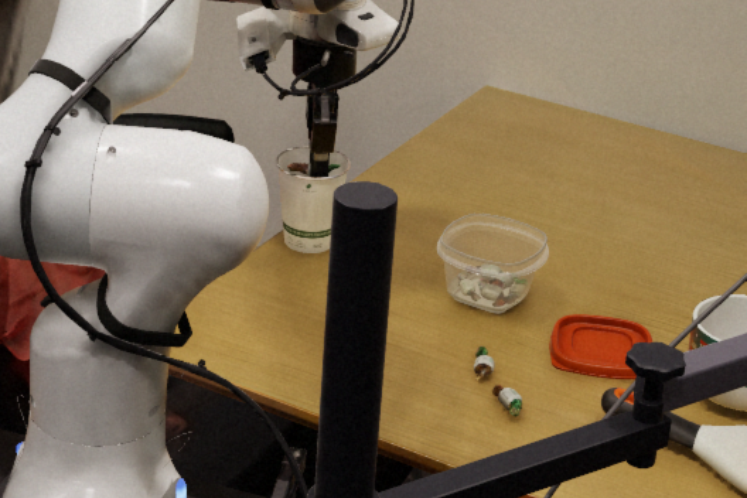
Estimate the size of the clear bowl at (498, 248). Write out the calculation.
Physical size ≈ 11.5 cm
Edges: (437, 244), (533, 276)
Size in the image = √((533 − 437)² + (276 − 244)²) = 101 px
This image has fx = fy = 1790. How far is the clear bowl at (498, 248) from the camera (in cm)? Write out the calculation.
Distance = focal length × physical size / size in the image = 1790 × 11.5 / 101 = 203.8 cm
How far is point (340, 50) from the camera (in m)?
2.03
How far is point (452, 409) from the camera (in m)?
1.87
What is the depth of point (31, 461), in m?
1.43
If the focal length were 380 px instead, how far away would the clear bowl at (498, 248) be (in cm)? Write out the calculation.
Distance = focal length × physical size / size in the image = 380 × 11.5 / 101 = 43.3 cm
